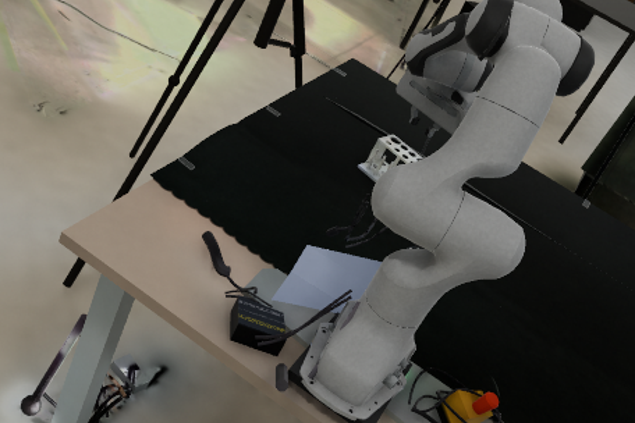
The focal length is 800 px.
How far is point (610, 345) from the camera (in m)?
1.859
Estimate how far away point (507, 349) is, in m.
1.696
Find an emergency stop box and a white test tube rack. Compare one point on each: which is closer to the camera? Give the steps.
Emergency stop box: at (475, 408), depth ~ 140.2 cm
White test tube rack: at (379, 164), depth ~ 202.2 cm
Comparison: 140.2 < 202.2
Answer: emergency stop box
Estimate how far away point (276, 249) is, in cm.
166.0
